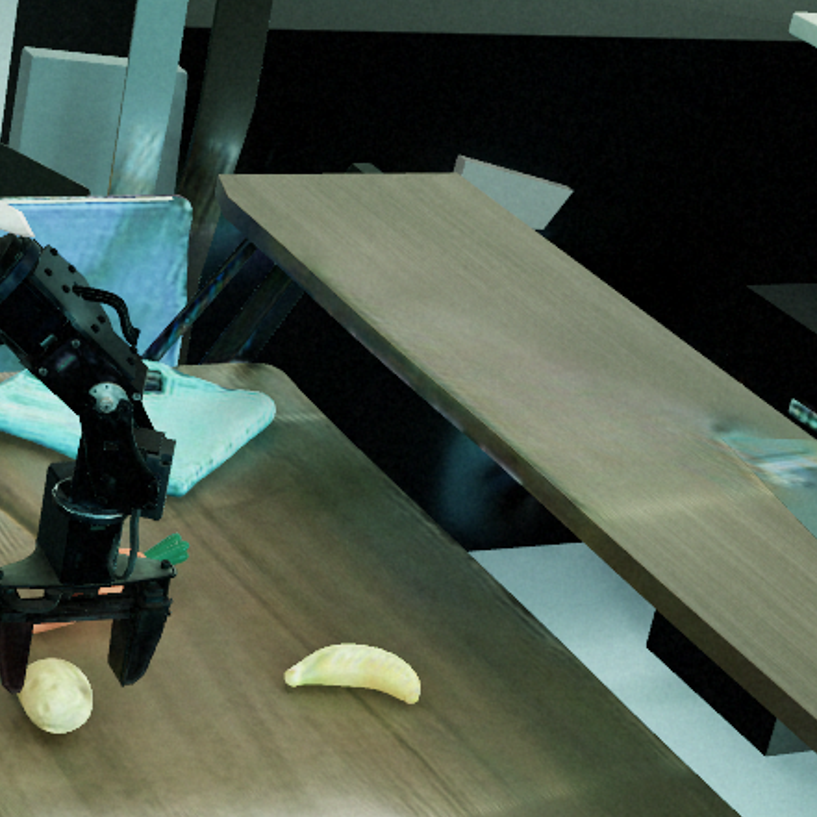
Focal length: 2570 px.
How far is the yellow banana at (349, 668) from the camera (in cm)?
140.4
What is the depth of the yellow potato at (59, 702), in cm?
138.6
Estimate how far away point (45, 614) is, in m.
1.29
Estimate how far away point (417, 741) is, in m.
1.37
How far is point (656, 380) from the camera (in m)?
1.51
